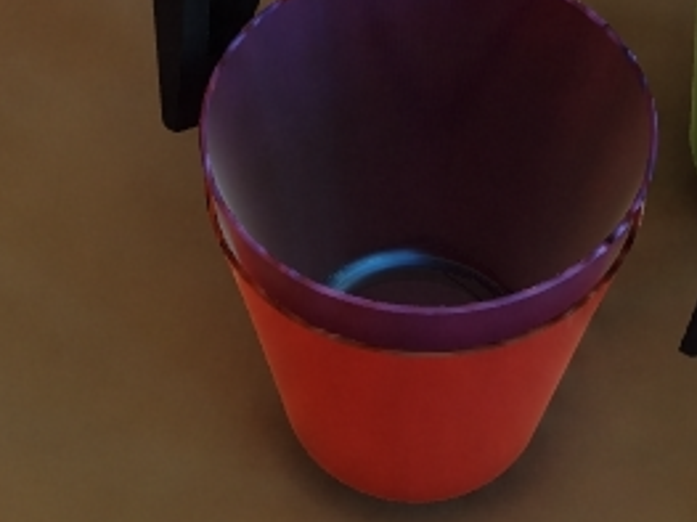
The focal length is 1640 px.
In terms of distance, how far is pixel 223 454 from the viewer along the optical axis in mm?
361

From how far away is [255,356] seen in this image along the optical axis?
0.375 meters

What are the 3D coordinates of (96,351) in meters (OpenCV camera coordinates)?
(-0.058, 0.021, 0.376)

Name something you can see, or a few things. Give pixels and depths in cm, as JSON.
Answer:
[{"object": "red plastic cup", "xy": [422, 422], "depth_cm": 30.7}, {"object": "purple plastic cup", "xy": [425, 75], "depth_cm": 32.9}]

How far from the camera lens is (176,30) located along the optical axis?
11.58 inches

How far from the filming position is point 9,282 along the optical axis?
0.387 m

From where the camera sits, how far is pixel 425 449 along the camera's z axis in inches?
12.61

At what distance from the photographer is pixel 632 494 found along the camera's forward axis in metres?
0.356

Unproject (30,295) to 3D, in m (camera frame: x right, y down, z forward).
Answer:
(-0.075, 0.008, 0.385)

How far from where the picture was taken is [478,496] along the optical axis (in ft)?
1.166

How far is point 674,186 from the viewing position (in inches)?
15.75

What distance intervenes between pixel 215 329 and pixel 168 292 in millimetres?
16

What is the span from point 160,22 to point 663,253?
148 millimetres
